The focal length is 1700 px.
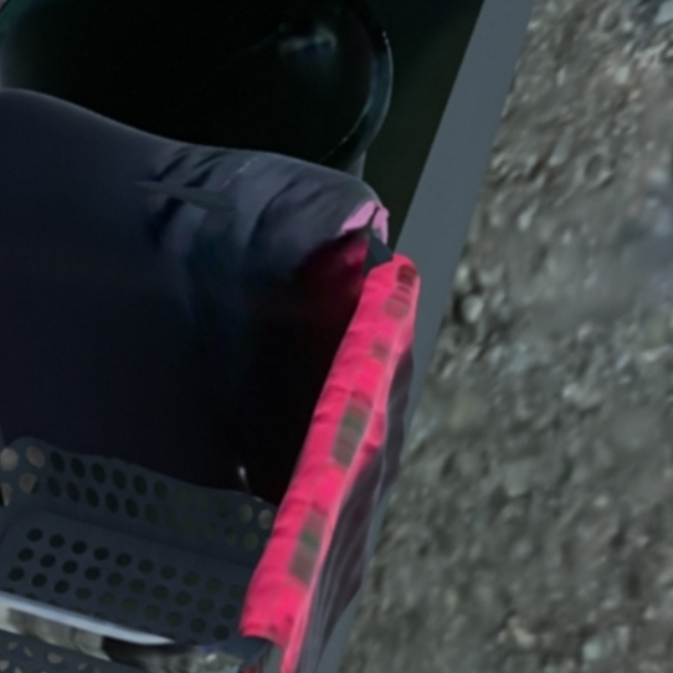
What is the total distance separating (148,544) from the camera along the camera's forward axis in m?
1.360

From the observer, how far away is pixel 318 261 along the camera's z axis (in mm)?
1064

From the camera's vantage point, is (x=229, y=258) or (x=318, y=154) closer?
(x=229, y=258)

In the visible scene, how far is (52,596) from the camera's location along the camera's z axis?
4.355ft

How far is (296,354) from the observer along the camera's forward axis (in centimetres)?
114.7

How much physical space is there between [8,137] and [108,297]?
0.442ft

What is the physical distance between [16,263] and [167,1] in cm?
44.8

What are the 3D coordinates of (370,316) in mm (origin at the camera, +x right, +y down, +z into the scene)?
(20, -12, 1011)

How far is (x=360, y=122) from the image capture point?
4.395ft

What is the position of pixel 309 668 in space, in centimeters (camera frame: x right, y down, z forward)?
(-1.7, 21.4, 108.8)

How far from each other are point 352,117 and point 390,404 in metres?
0.445

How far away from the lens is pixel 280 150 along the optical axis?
1.627 meters

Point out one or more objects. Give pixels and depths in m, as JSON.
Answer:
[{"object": "dark cloth", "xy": [102, 308], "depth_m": 1.170}, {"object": "grey plastic laundry basket", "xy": [139, 652], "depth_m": 0.876}, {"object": "bright pink cloth", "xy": [309, 576], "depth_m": 0.920}]

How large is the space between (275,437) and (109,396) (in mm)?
127

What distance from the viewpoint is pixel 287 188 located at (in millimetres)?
1066

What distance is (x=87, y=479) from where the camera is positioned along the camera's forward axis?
133.0 centimetres

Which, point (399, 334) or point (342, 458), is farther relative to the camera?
point (399, 334)
